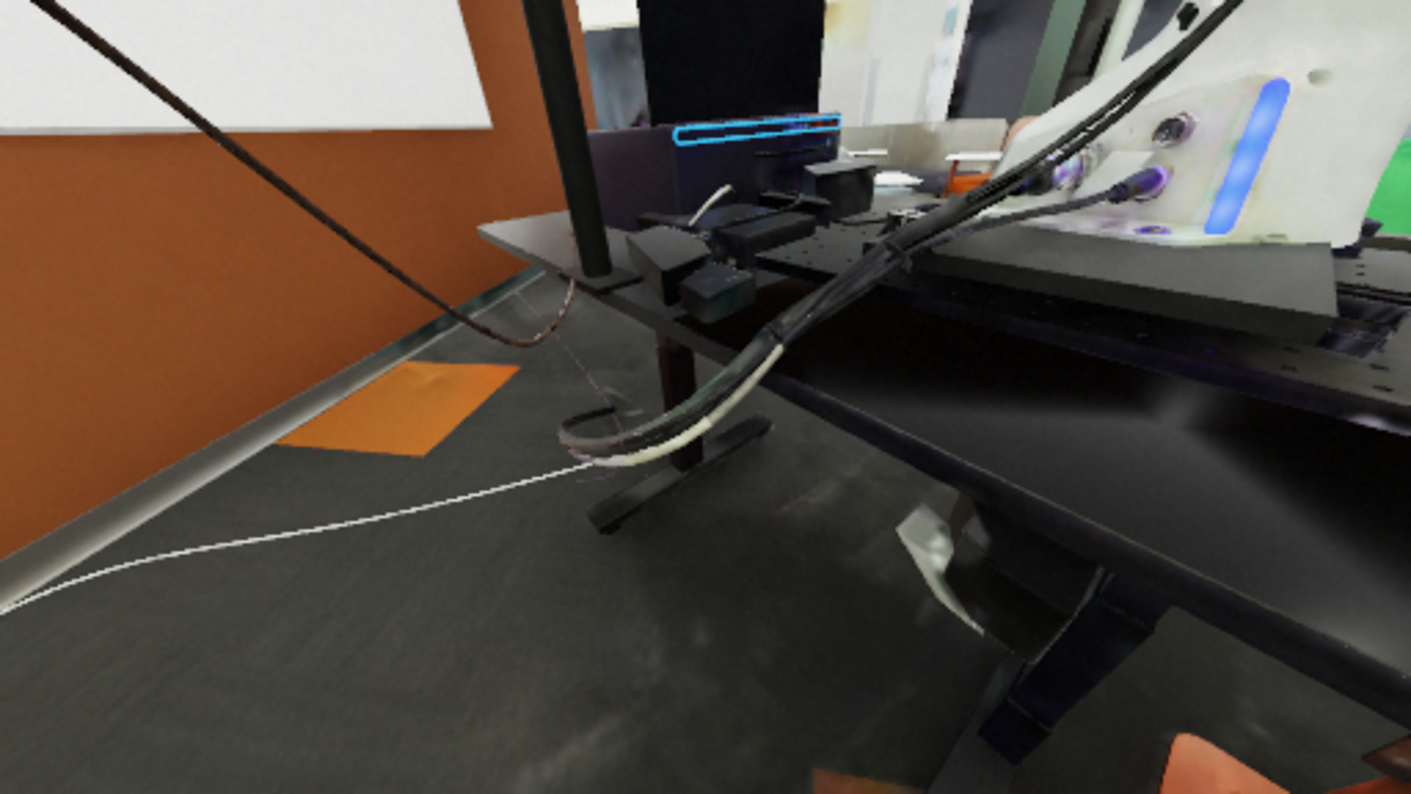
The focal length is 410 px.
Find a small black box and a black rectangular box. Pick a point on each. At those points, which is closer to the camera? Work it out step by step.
Small black box: at (709, 288), depth ≈ 30.4 cm
Black rectangular box: at (660, 246), depth ≈ 38.6 cm
Compare the depths: 30.4 < 38.6
Closer to the camera: small black box
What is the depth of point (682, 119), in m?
0.489
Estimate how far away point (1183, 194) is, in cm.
25.0
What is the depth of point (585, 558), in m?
1.000
